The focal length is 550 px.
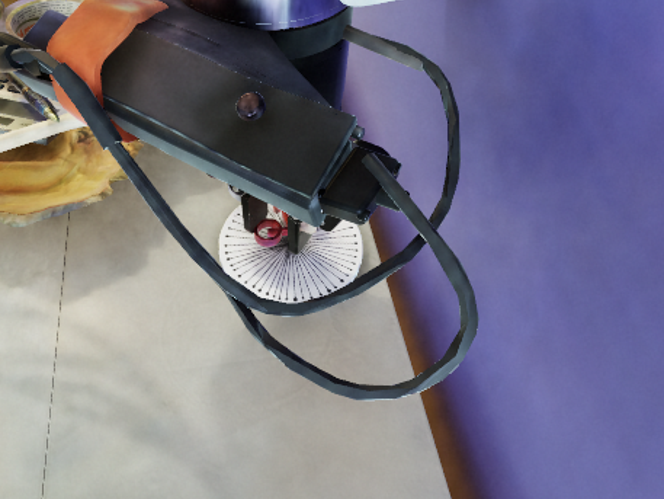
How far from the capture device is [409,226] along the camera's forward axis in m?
0.394

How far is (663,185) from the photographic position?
0.171 meters

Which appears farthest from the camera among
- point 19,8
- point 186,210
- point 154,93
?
point 19,8

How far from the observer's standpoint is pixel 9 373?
331mm

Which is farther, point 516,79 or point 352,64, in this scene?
point 352,64

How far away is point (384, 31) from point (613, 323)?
26.6 cm

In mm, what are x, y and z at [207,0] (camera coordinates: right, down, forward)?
(-49, -97, 213)

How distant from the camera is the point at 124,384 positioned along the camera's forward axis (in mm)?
334

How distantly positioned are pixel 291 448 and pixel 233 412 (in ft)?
0.134

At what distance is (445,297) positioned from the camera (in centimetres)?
34.8

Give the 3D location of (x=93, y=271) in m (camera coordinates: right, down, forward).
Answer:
(-0.166, 0.015, 0.378)

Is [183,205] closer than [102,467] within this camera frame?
No

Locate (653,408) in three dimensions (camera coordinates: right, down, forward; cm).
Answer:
(10.5, 5.2, 18.8)

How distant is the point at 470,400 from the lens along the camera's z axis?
0.333 m

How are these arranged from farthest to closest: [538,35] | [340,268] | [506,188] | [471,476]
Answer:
1. [340,268]
2. [471,476]
3. [506,188]
4. [538,35]

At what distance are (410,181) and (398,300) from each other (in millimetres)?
107

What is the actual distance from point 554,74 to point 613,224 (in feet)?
0.203

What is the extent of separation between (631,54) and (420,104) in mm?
174

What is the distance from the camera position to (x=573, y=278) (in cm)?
22.0

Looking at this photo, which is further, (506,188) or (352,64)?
(352,64)

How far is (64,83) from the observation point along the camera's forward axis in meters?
0.190

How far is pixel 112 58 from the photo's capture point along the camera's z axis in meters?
0.202

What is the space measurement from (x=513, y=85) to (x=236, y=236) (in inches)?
8.75
